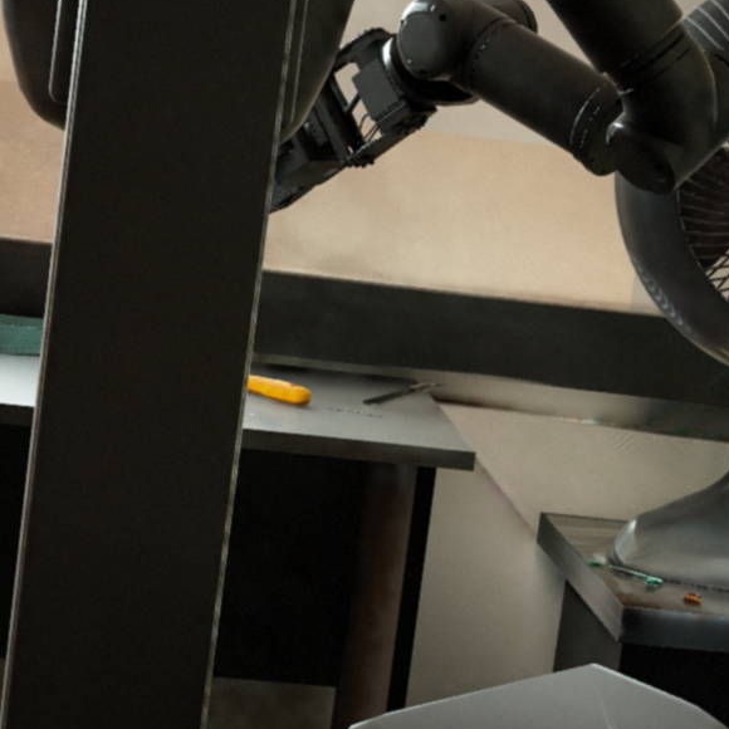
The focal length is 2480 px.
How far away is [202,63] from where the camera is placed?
1.74 m

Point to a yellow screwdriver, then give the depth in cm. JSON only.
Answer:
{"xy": [268, 389], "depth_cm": 237.3}

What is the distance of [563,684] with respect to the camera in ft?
5.47

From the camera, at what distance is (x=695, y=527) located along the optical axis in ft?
8.04

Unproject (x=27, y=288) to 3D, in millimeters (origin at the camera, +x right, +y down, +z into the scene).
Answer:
(-349, -79, 2565)

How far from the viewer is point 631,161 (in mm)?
2062

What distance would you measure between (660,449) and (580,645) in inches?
10.14

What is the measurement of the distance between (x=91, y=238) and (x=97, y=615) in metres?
0.28

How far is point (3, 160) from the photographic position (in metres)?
2.56

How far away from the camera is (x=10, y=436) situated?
2.54m

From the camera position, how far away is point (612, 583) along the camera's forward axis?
2.36 m

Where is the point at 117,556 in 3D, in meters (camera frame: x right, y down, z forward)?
(-0.179, 0.139, 1.793)

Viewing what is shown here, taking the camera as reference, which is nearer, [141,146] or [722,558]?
[141,146]

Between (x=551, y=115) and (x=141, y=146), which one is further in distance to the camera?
(x=551, y=115)

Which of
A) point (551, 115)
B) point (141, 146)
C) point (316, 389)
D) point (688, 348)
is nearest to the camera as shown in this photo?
point (141, 146)

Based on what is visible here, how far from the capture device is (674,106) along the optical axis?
2.01 meters

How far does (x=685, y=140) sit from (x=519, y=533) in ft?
2.48

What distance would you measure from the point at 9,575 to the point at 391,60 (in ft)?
2.30
